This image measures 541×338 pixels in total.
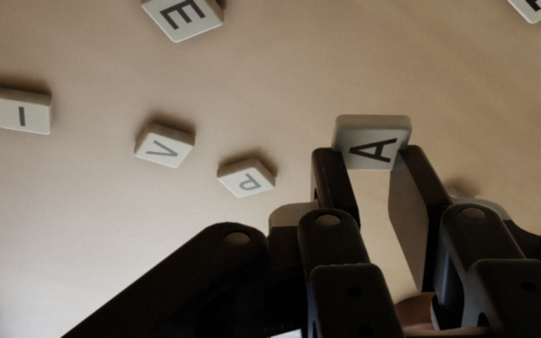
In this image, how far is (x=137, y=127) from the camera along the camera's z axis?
0.799 ft

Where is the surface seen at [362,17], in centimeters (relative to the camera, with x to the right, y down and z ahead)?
(2.8, -4.7, 19.8)

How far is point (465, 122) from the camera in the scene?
9.48 inches

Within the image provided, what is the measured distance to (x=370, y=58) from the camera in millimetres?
213

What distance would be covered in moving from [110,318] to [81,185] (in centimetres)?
18.5

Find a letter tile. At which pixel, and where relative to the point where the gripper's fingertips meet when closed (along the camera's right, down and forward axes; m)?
(359, 136), offset (-0.003, -0.011, -0.014)

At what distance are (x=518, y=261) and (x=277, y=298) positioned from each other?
1.75 inches

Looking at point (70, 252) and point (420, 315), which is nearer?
point (70, 252)

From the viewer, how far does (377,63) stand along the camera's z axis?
21.5 cm

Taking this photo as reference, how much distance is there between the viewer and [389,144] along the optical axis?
6.41 inches

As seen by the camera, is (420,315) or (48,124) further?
(420,315)

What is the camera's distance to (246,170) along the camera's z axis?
10.18 inches

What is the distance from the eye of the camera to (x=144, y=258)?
1.098 ft

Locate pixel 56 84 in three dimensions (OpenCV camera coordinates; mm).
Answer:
(-74, -29, 224)

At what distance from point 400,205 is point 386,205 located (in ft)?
0.420

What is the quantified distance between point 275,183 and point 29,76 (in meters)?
0.104

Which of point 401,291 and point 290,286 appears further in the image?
point 401,291

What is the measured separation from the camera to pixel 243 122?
24.1cm
